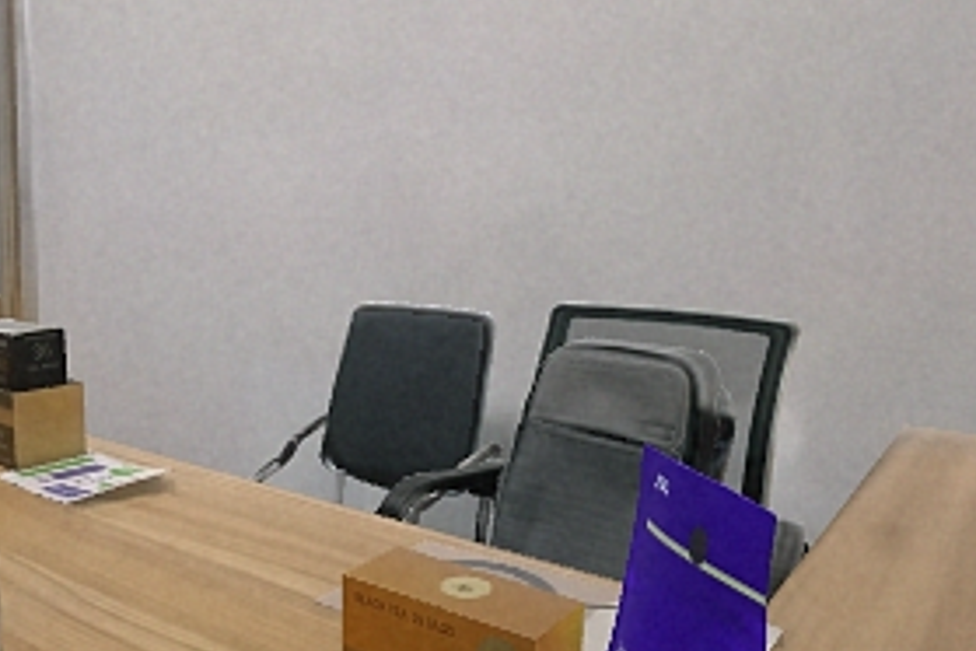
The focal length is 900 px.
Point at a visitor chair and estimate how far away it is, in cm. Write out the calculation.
Location: (411, 397)
Endpoints: (367, 301), (377, 486)
Apparent size = sqrt((377 - 367)^2 + (486 - 301)^2) = 185 px
Real size ≈ 43.2 cm
Depth = focal length * real size / apparent size = 900 * 43.2 / 185 = 210.2 cm
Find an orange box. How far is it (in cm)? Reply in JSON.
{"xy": [456, 638], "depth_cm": 57.8}
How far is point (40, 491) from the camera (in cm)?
104.5
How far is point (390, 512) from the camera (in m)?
1.477
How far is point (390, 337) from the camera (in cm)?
209.8
